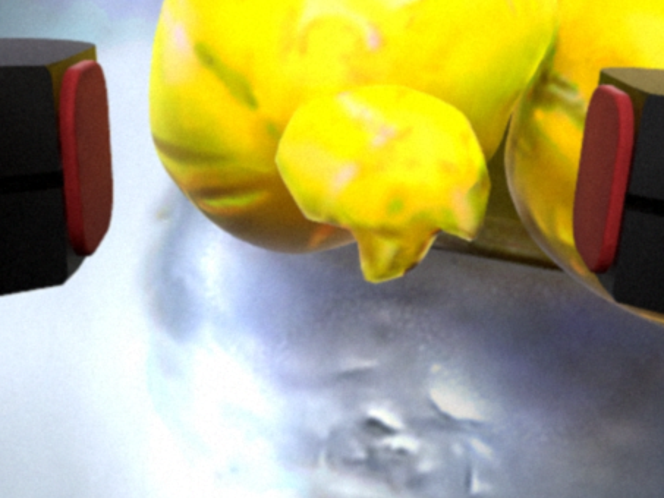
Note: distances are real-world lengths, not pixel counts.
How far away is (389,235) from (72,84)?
0.064m

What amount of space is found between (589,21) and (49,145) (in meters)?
0.165

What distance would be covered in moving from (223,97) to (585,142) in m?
0.085

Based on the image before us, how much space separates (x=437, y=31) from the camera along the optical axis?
0.180 metres

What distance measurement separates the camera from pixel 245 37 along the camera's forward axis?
0.597ft

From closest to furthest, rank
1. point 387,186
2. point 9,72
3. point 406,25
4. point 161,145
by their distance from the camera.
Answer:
point 9,72
point 387,186
point 406,25
point 161,145

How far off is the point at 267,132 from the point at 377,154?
0.044 m

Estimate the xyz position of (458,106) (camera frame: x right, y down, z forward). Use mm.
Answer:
(31, -36, 191)

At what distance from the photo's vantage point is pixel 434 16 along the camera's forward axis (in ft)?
0.591

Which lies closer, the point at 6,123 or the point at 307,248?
the point at 6,123

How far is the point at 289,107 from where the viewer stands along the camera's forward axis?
18.0 centimetres

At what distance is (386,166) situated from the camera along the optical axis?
148 millimetres

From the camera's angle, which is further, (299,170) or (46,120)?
(299,170)

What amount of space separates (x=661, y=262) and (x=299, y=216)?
3.90 inches

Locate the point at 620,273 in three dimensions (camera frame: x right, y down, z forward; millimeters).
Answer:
(52, 4, 136)

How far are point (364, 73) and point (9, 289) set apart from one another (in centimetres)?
8.9

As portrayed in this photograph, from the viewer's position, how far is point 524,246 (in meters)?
0.287

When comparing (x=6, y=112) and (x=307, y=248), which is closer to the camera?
(x=6, y=112)

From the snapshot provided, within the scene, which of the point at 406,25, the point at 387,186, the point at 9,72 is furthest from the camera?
the point at 406,25

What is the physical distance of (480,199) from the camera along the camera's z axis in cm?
14.9

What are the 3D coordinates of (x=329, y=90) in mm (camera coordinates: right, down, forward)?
(-1, -36, 175)

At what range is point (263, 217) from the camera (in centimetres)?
20.9

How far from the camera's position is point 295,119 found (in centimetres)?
16.4
